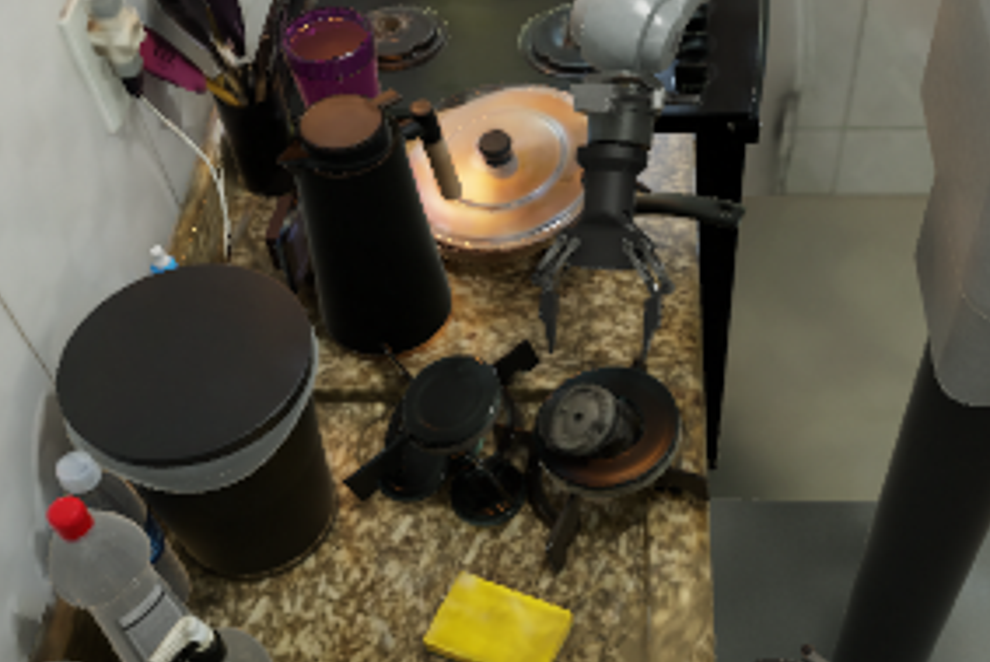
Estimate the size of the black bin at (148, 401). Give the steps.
Actual span ≈ 21.1 cm
Edges: (59, 408), (310, 324)
Span in the image = √((310 - 59)² + (408 - 324)²) = 265 px
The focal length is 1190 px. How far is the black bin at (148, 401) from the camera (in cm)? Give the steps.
Depth = focal length × actual span / span in the image = 1190 × 21.1 / 265 = 94.8 cm
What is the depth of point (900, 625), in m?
1.516
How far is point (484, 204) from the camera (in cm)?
132.8
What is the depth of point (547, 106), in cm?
140.6
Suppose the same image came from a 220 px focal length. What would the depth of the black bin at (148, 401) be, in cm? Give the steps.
Depth = focal length × actual span / span in the image = 220 × 21.1 / 265 = 17.5 cm
